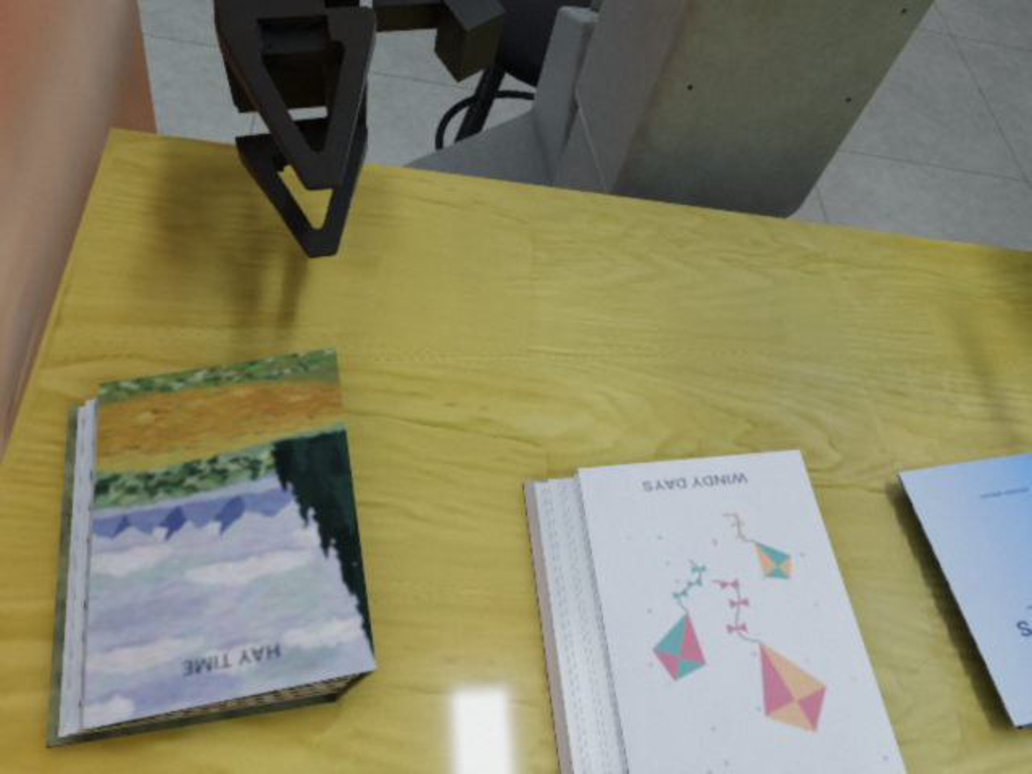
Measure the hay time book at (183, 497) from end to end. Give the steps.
Actual size ≈ 17.5 cm
Edge pixels: (168, 372), (212, 721)
Size in the image = √((212 − 168)² + (721 − 372)²) = 352 px
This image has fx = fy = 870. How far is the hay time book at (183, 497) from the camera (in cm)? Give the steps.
Distance from the camera = focal length × actual size ÷ size in the image = 870 × 17.5 ÷ 352 = 43.3 cm
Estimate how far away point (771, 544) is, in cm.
46.8
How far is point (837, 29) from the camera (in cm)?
62.4
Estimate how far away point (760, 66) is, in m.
0.64
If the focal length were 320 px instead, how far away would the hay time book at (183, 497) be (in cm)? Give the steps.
Distance from the camera = focal length × actual size ÷ size in the image = 320 × 17.5 ÷ 352 = 15.9 cm
